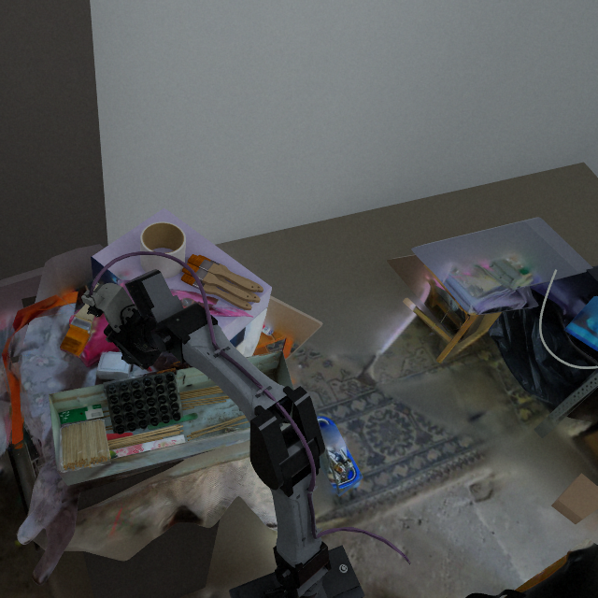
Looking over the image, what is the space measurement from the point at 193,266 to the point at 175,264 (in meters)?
0.042

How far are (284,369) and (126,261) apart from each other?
1.247ft

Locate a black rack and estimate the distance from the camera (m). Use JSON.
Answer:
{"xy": [161, 405], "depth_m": 1.343}

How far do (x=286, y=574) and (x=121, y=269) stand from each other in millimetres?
643

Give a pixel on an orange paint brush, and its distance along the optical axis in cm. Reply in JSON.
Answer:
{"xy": [74, 341], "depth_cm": 129.3}

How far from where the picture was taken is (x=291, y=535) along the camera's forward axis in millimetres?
1072

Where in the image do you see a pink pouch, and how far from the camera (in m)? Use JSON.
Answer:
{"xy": [218, 310], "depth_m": 1.324}

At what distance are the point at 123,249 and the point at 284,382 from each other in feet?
1.371

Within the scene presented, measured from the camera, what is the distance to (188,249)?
1.414 meters

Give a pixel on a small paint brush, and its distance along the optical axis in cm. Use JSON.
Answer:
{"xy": [241, 305], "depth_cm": 134.1}

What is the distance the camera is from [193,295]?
4.365 feet

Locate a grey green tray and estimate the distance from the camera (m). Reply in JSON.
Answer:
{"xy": [132, 462], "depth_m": 1.261}

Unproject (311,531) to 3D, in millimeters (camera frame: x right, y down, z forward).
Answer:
(20, 364, 1087)

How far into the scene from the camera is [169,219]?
1.457m

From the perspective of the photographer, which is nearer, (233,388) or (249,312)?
(233,388)

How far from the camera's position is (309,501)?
1.039 meters

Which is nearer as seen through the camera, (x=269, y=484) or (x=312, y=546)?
(x=269, y=484)

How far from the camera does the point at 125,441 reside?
4.312ft

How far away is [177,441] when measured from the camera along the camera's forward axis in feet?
4.405

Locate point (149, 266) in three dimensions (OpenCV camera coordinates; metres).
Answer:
(-0.287, -0.062, 1.336)

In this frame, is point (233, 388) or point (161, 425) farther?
point (161, 425)

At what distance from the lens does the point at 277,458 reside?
94.9cm
